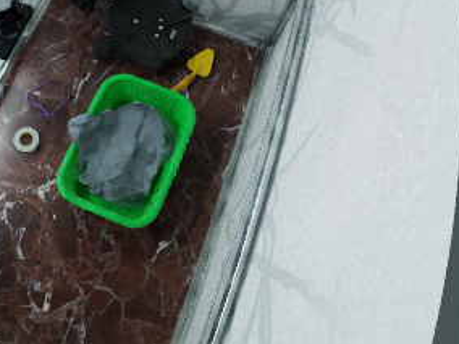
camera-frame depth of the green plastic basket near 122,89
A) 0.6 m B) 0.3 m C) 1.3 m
C) 1.3 m

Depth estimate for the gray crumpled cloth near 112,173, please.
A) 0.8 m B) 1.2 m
B) 1.2 m

